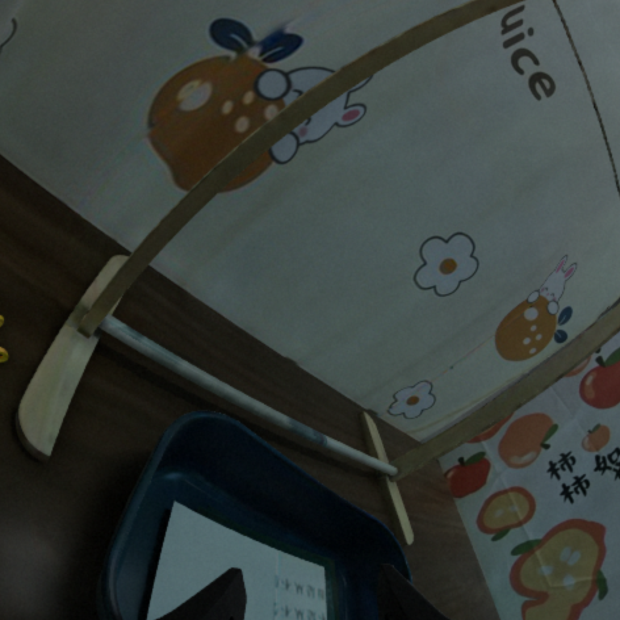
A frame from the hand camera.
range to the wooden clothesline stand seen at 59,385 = 17.7 centimeters
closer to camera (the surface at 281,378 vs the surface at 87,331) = The surface at 87,331
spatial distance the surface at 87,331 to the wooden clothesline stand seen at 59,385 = 5.0 centimeters
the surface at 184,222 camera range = 19.1 centimeters
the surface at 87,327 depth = 21.4 centimeters
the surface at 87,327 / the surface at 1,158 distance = 24.5 centimeters
